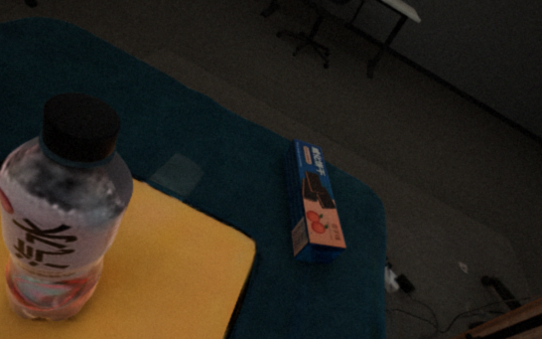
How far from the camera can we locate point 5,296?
262mm

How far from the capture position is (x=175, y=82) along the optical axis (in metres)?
0.60

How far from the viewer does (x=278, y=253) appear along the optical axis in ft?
1.34

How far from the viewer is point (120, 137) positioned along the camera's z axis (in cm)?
44.7

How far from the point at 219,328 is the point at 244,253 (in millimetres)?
97

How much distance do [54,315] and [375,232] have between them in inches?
17.67

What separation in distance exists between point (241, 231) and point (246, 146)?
18.5 centimetres

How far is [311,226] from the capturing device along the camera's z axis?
0.41 metres

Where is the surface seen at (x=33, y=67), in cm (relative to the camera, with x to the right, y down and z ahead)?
(-34.2, -14.3, 48.0)

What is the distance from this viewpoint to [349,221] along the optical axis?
1.690 ft

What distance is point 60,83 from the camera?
0.48 meters

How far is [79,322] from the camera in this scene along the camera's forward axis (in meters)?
0.27

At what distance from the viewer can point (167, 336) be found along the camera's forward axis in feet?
0.93

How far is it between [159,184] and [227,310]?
0.613ft

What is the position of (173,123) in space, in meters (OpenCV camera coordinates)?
(-0.153, -0.067, 0.514)

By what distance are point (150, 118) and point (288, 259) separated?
303mm

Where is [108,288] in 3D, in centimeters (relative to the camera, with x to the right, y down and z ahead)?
(-15.3, 11.7, 29.6)

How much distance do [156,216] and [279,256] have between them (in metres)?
0.16
